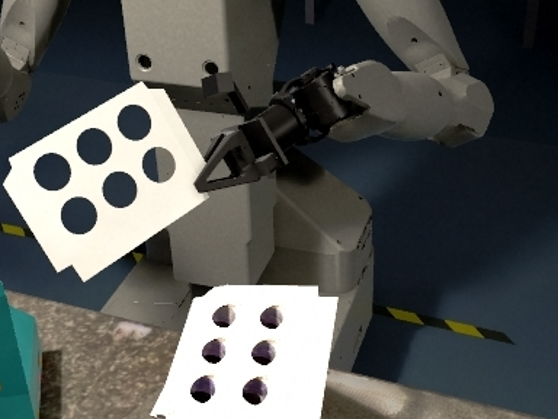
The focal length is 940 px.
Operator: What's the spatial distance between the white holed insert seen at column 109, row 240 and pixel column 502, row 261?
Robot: 161 centimeters
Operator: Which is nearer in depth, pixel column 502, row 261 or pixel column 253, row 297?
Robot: Pixel column 253, row 297
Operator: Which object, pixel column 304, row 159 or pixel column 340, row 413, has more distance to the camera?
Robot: Pixel column 304, row 159
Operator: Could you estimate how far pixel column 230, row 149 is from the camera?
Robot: 115 centimeters
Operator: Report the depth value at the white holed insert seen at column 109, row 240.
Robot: 108 centimeters
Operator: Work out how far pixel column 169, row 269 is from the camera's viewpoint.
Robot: 208 centimeters
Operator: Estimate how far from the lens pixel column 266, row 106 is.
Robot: 173 centimeters
